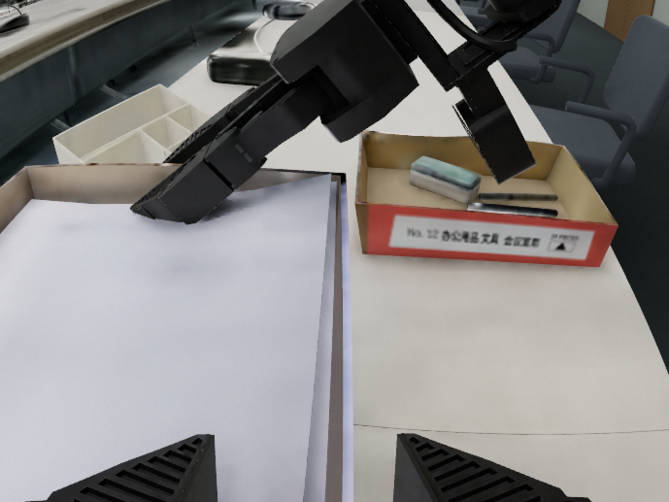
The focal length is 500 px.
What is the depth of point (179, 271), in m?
0.231
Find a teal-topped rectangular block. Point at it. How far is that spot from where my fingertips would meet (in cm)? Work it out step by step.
Where the fingertips would meet: pixel (305, 481), depth ≈ 11.4 cm
Teal-topped rectangular block: pixel (466, 184), depth ≈ 66.6 cm
Forward = object depth - fingertip depth = 66.6 - 11.4 = 55.2 cm
Right of the fingertips ≈ 23.3 cm
Down from the fingertips ≈ -11.5 cm
Straight-line distance = sqrt(forward^2 + right^2 + down^2) = sqrt(55.2^2 + 23.3^2 + (-11.5)^2) = 61.0 cm
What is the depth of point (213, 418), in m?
0.154
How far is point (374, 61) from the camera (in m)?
0.228
